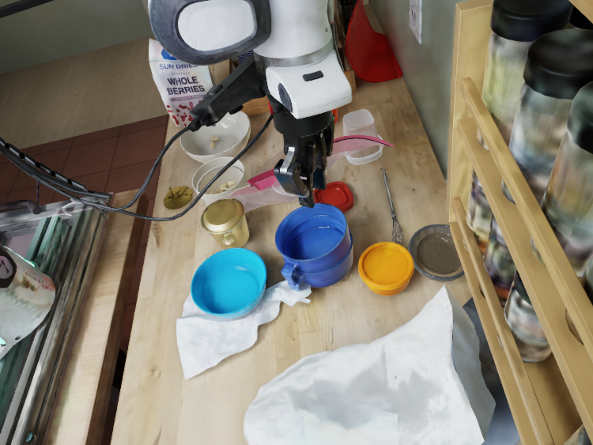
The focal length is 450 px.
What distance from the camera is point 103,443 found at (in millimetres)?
1514

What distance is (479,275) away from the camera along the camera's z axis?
14.24 inches

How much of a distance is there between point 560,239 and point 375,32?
37.78 inches

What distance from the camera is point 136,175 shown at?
2.39 metres

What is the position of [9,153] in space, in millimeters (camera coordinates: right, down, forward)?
(-319, -76, 500)

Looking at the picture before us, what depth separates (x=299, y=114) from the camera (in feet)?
1.48

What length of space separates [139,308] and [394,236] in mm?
420

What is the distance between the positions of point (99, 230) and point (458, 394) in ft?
2.48

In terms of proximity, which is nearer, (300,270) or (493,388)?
(493,388)

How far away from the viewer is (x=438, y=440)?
0.39 m

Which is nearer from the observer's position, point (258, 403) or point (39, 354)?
point (258, 403)

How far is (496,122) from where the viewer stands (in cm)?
29.5

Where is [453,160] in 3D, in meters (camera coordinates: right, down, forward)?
(0.139, -0.054, 0.397)

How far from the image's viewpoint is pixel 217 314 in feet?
2.06

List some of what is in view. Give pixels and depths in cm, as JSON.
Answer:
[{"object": "small dark grey dish", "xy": [432, 237], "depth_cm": 67.6}, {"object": "light blue bowl", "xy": [220, 292], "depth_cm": 69.7}, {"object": "blue cup", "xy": [329, 236], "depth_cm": 68.6}, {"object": "red flexible mat", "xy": [373, 48], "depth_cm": 103.3}]

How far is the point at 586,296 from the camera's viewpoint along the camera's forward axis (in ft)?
0.66

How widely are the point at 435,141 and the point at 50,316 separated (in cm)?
73.0

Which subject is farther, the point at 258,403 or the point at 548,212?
the point at 258,403
